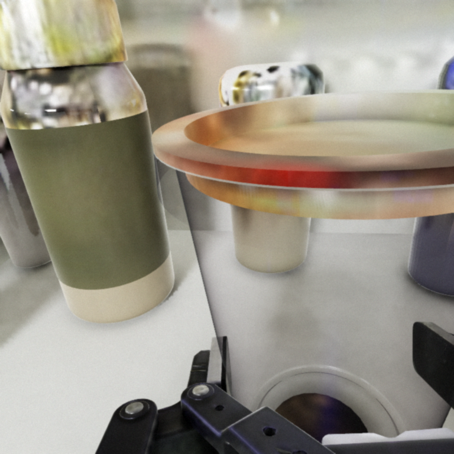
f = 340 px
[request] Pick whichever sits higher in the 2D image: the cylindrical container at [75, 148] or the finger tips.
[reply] The cylindrical container at [75, 148].
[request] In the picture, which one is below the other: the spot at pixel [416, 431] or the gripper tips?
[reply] The spot at pixel [416, 431].
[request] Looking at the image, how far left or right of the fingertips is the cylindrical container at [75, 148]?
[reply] Left 114 mm.
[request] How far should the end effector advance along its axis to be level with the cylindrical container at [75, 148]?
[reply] 22 mm.
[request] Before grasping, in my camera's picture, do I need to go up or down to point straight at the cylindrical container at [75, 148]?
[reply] Up.
